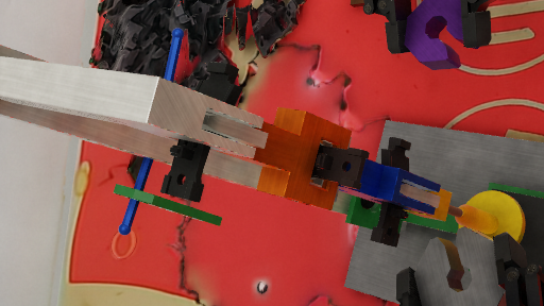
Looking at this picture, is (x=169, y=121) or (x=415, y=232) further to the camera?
(x=415, y=232)

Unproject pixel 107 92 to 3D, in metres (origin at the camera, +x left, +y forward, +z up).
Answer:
(0.055, 0.278, 0.020)

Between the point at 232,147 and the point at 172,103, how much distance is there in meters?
0.03

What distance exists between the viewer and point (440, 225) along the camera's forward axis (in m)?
0.55

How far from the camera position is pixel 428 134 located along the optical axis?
602 mm

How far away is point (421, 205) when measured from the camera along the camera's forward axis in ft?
1.30

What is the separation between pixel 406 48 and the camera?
0.48m

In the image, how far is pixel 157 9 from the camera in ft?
2.57

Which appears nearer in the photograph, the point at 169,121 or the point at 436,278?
the point at 169,121

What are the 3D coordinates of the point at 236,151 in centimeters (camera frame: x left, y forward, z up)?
(1.3, 29.4, 0.1)

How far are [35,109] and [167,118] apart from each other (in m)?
0.12

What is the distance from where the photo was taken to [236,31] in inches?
29.65

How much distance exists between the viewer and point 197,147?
0.30 m

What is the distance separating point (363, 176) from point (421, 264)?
9.4 centimetres

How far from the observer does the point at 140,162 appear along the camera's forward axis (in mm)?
805

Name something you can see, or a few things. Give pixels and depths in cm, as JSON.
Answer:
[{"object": "tester", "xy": [120, 111], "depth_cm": 27.1}, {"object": "black clip", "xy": [190, 158], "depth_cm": 29.8}]

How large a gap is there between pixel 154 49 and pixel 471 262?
44.0 cm

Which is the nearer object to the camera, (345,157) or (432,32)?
(345,157)
